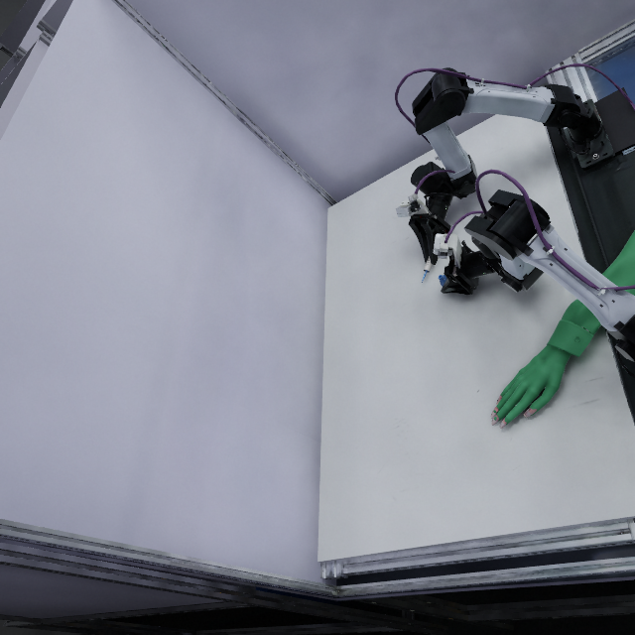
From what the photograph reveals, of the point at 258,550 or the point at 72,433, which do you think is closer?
the point at 72,433

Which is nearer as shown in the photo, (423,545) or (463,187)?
(423,545)

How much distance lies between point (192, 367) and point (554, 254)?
73.6 cm

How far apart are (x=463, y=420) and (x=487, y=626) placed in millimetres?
931

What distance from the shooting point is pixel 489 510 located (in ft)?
3.517

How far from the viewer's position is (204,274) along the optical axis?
4.325 feet

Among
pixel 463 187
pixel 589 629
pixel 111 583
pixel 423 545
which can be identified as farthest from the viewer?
pixel 589 629

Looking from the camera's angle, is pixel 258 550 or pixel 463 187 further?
pixel 463 187

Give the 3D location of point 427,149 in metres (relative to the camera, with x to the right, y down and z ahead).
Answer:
(0.340, -0.521, 1.735)

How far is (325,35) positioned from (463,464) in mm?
1115

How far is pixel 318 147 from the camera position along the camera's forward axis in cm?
174.8

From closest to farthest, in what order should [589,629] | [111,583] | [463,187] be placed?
1. [111,583]
2. [463,187]
3. [589,629]

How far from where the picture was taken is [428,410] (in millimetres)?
1266

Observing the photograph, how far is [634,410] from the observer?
0.995 meters

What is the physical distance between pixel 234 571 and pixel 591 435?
2.339 ft

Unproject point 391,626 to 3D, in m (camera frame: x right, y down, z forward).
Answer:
(0.224, 0.938, 1.701)

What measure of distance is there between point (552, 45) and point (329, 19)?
0.579 metres

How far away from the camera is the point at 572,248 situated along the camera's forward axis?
47.57 inches

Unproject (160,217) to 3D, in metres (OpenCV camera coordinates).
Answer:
(-0.356, -0.226, 1.269)

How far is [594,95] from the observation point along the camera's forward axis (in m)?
1.362

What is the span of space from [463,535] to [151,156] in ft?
3.517

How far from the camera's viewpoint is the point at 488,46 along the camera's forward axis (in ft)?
4.784

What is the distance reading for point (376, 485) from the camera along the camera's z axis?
1.266 metres
